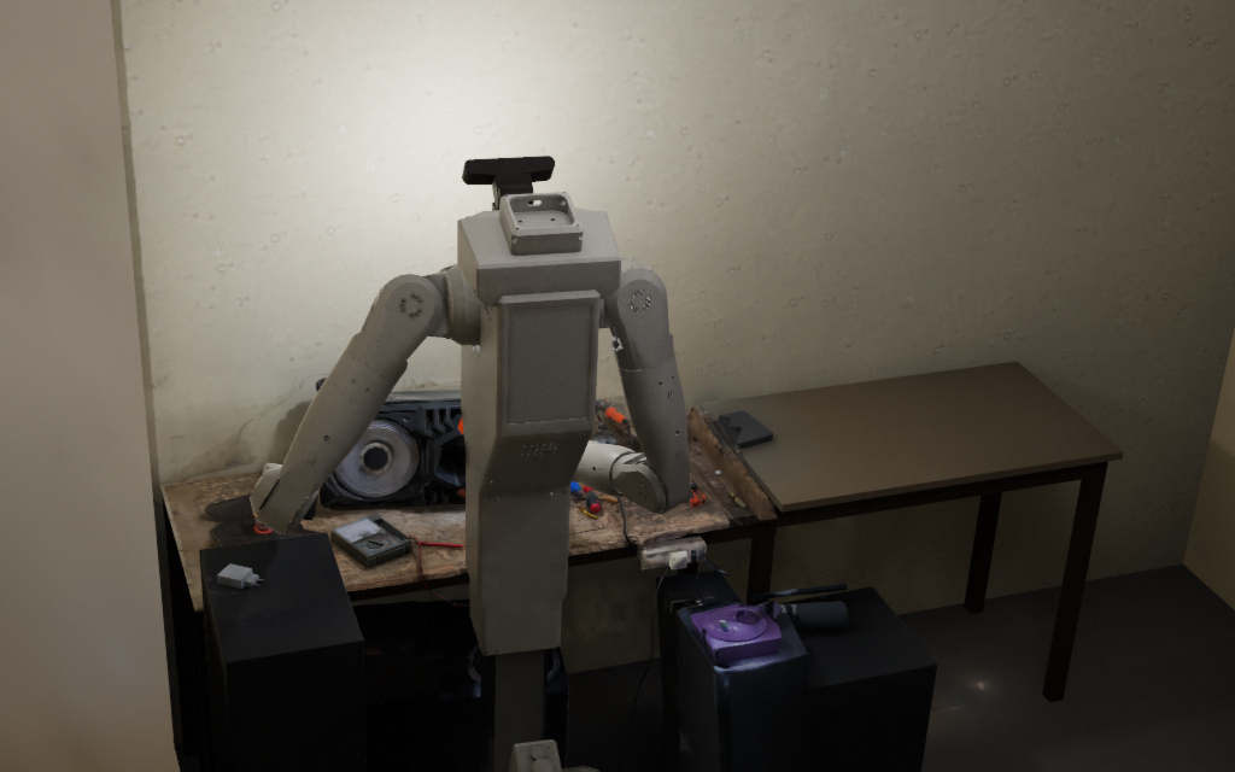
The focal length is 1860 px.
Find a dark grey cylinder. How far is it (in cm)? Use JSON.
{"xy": [806, 618], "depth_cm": 439.7}
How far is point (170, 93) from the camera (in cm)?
397.6
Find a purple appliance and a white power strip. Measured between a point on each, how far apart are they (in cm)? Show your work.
Purple appliance: at (733, 635), depth ≈ 416.0 cm
White power strip: at (666, 553), depth ≈ 427.9 cm
Difference in the image plane ≈ 22.8 cm
Depth difference = 427.9 − 416.0 = 11.9 cm
Straight-line distance = √(difference in the image plane² + depth difference²) = √(22.8² + 11.9²) = 25.7 cm
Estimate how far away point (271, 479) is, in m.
3.42
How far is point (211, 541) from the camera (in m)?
4.17
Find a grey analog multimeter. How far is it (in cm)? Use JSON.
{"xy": [381, 541], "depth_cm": 414.6}
